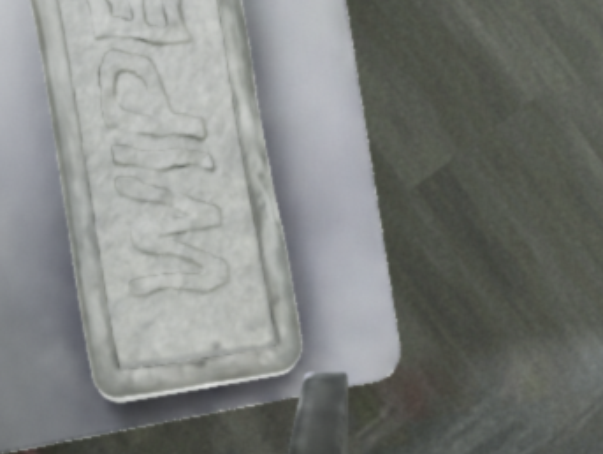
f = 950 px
Find the depth of the spot at pixel (566, 365).
A: 50.0 inches B: 464.0 inches C: 105.0 inches D: 220.8 inches
A
What's the depth of the spot at pixel (544, 289) in this frame?
A: 101.5 inches B: 50.4 inches C: 71.6 inches D: 144.1 inches
B
Kindly provide the distance between the spot at pixel (127, 16) and the spot at pixel (566, 365).
A: 44.6 inches B: 24.6 inches
A
Now find how far the eraser at (203, 190) is from the spot at pixel (544, 289).
A: 43.7 inches B: 161.6 inches C: 22.7 inches D: 84.0 inches
A
